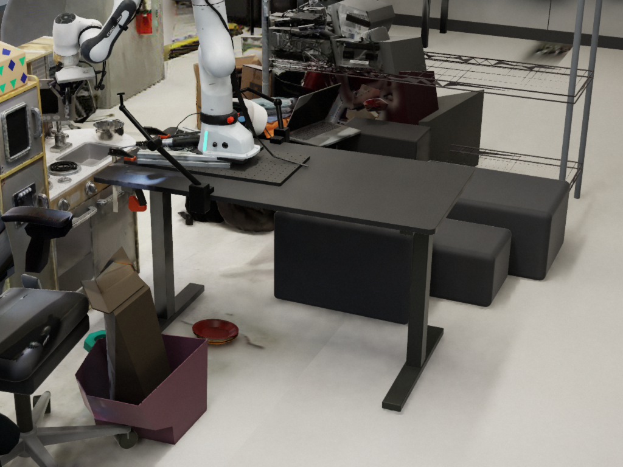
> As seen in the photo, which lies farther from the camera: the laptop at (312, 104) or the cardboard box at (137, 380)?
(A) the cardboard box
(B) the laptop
(B) the laptop
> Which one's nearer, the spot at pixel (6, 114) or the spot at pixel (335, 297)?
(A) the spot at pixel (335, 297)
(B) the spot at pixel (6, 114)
(B) the spot at pixel (6, 114)
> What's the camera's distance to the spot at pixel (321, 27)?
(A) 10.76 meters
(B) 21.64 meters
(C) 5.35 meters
(C) 5.35 meters
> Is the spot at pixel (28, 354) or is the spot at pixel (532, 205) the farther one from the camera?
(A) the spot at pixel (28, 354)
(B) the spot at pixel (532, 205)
(B) the spot at pixel (532, 205)
